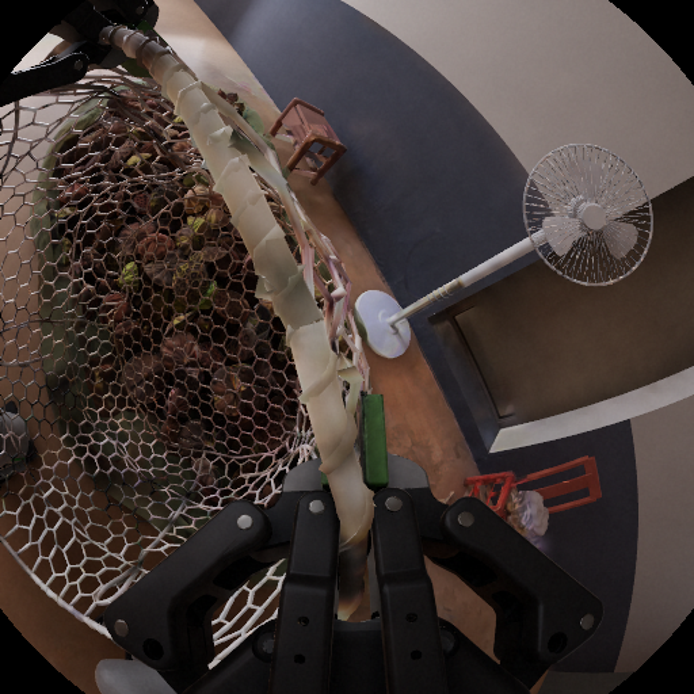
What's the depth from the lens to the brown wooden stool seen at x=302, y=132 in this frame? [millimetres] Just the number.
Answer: 1202
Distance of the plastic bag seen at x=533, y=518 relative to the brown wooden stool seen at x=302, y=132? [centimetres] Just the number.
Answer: 215.2
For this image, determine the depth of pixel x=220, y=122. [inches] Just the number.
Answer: 1.9
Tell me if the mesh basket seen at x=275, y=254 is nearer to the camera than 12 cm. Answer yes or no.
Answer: yes
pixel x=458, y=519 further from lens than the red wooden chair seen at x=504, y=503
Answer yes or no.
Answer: no
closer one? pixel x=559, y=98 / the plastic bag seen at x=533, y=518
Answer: pixel x=559, y=98
